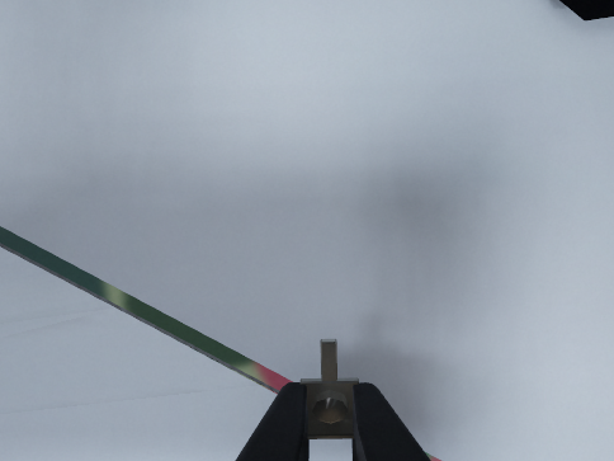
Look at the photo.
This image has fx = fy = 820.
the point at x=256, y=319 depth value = 13.8 cm
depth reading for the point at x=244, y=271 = 13.3 cm
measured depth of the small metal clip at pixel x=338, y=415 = 11.1 cm
